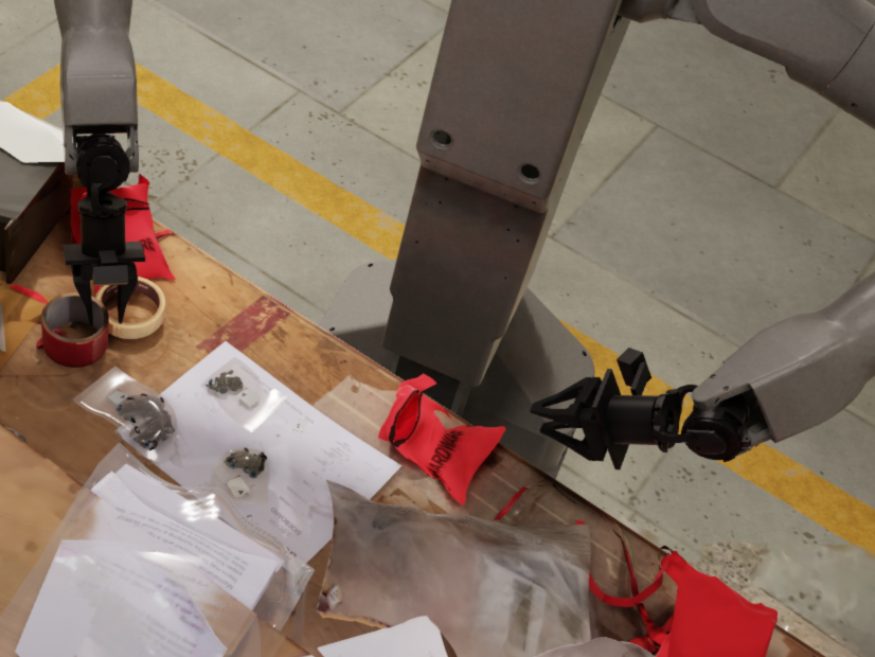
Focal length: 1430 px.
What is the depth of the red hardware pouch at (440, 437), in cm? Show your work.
Real size ~ 13.5 cm
Opposite edges: (393, 405), (480, 464)
Size in the image = sqrt((480 - 393)**2 + (464 - 405)**2) = 105 px
Depth = focal length * real size / size in the image = 1430 * 13.5 / 105 = 183.9 cm
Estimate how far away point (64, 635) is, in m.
1.446
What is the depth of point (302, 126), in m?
3.452
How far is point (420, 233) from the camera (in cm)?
203.5
